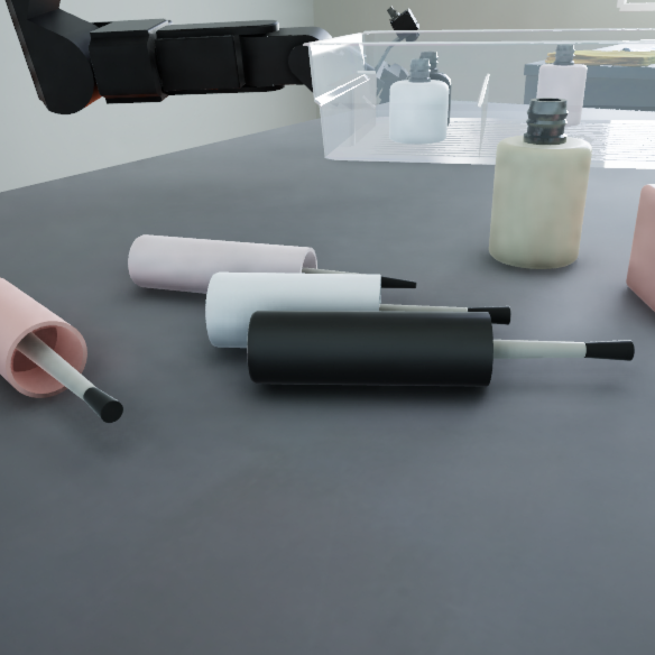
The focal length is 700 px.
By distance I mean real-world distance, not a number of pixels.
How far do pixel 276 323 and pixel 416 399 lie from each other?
1.36 inches

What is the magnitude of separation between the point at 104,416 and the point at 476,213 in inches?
7.71

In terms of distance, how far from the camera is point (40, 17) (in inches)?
34.45

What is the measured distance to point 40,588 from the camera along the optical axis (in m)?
0.10

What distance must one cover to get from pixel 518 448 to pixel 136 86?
33.65 inches

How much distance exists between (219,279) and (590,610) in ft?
0.35

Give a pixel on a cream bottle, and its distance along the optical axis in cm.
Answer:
[526, 239], 22.0 cm

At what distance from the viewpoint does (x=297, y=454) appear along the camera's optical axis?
0.13 metres

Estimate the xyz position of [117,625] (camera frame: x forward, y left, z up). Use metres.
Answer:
(0.098, 0.029, -0.041)

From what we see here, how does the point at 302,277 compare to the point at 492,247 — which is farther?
the point at 492,247

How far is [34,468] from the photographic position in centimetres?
13.2

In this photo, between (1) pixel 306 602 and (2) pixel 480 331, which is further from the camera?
(2) pixel 480 331

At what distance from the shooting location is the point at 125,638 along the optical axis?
96 mm

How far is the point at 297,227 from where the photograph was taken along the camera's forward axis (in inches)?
10.77

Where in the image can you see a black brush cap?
(384, 342)

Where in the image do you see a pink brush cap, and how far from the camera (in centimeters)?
[34,334], 16.0 centimeters

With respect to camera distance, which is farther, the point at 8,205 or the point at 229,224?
the point at 8,205

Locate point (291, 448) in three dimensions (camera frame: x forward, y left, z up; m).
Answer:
(0.137, 0.007, -0.023)

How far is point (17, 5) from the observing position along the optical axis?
84.4cm

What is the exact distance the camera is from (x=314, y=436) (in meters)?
0.14
